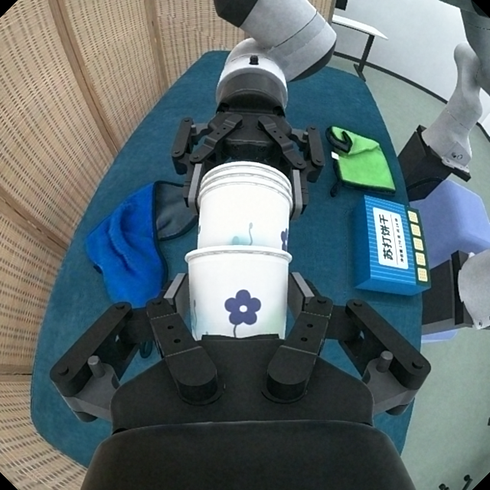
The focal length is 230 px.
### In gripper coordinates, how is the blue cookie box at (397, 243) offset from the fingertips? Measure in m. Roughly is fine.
Right: 0.27 metres, down: 0.02 metres, forward: 0.17 metres

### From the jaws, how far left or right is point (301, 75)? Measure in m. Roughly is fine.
Right: 0.09 metres

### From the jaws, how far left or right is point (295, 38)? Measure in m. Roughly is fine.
Right: 0.07 metres

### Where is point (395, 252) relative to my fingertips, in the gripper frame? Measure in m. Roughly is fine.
Right: 0.26 metres, down: 0.03 metres, forward: 0.16 metres

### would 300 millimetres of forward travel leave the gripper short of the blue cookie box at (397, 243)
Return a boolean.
False

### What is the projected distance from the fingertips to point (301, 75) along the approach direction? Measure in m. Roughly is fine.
~0.17 metres

